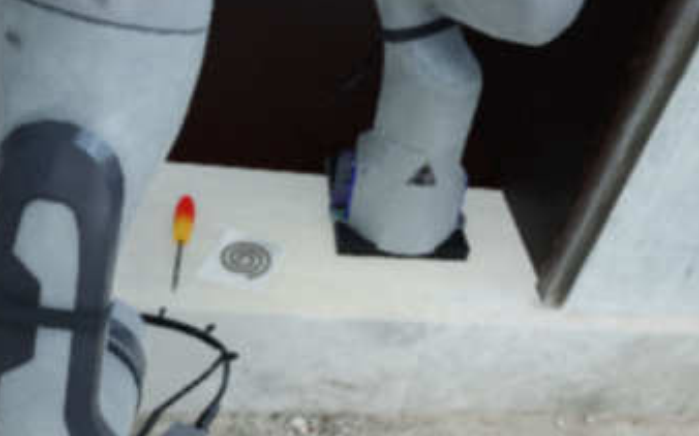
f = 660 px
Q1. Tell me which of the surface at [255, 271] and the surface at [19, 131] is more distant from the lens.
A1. surface at [255, 271]

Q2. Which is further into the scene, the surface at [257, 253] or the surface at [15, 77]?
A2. surface at [257, 253]

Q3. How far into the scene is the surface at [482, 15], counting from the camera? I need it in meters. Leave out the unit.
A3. 0.626

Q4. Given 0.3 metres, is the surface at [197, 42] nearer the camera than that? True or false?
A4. false

